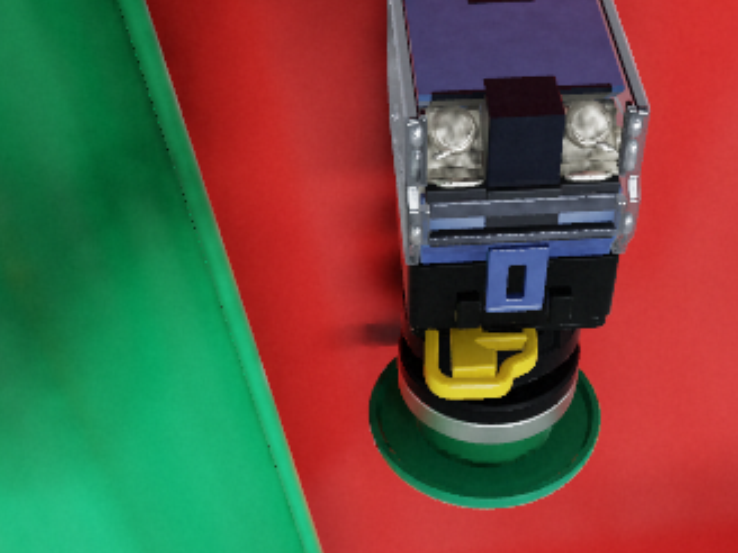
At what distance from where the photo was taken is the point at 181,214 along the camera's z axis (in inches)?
5.99

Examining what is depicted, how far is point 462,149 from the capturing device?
0.492ft

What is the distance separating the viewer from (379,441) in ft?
0.65

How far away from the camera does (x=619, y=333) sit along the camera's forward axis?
0.732ft

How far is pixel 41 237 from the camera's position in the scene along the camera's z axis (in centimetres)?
13.6

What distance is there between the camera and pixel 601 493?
255 mm

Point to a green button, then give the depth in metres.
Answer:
[478,111], 0.152 metres

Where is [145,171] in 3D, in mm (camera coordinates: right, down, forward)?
(-25, -12, 146)

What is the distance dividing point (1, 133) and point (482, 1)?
0.213 ft

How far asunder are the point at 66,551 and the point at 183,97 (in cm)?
6.7

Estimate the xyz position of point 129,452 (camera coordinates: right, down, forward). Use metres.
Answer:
(-0.030, 0.022, 0.159)

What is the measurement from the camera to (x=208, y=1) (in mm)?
175

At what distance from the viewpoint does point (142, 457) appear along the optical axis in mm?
162
